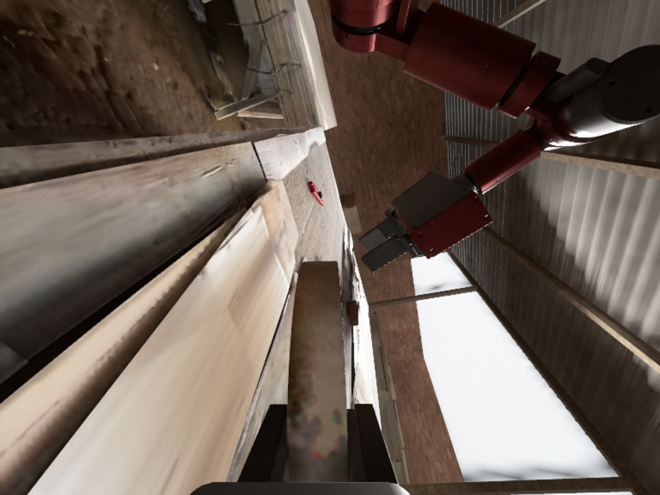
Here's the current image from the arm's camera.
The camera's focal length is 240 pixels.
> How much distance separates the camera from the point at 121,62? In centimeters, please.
108.3
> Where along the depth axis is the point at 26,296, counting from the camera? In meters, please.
0.108
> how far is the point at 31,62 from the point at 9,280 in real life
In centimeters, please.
119.6
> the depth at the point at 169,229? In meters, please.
0.191
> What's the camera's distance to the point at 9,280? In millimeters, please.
104
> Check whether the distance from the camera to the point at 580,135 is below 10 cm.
no
